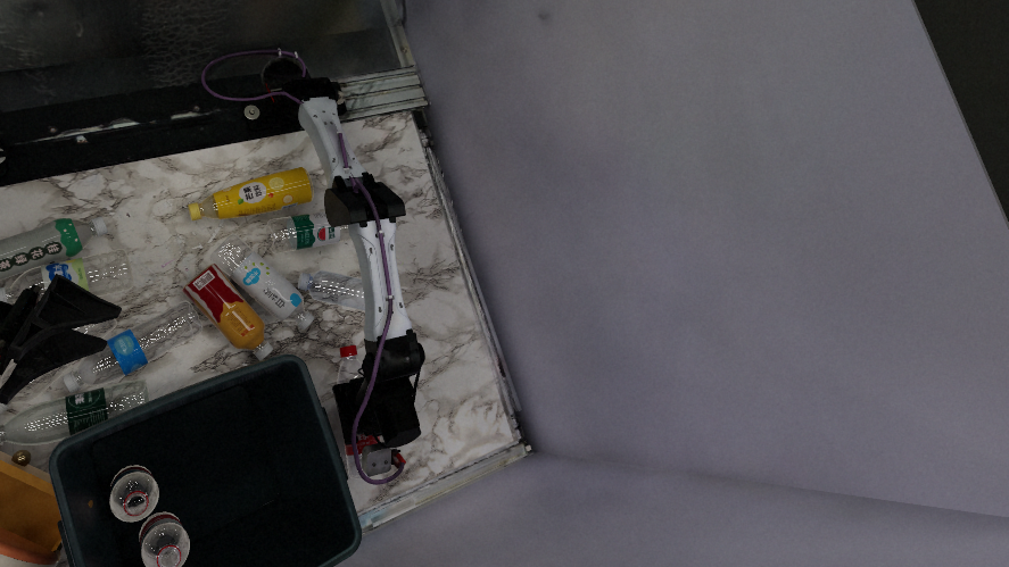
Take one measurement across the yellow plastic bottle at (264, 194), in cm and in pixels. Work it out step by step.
True size: about 20.4 cm
Opposite edges: (198, 211), (311, 182)
Size in pixels = sqrt((311 - 198)^2 + (211 - 182)^2) = 117 px
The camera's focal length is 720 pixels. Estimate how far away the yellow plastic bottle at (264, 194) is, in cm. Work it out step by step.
Depth = focal length * true size / size in pixels = 720 * 20.4 / 117 = 125.5 cm
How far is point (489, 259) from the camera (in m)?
1.46
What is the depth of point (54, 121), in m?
1.23
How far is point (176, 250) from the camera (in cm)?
126.0
